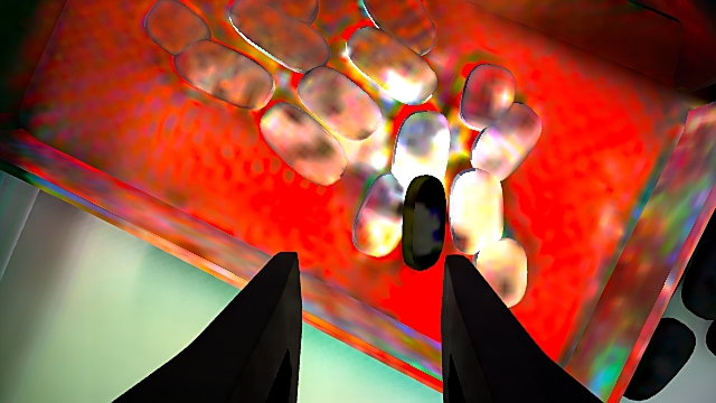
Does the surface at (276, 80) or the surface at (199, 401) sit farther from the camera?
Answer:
the surface at (276, 80)
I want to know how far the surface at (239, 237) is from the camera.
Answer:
roughly 6.6 inches
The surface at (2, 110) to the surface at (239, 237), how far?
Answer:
roughly 2.3 inches
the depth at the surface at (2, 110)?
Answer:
roughly 6.6 inches
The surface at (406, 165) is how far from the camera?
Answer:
roughly 6.4 inches
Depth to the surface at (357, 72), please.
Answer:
roughly 6.7 inches
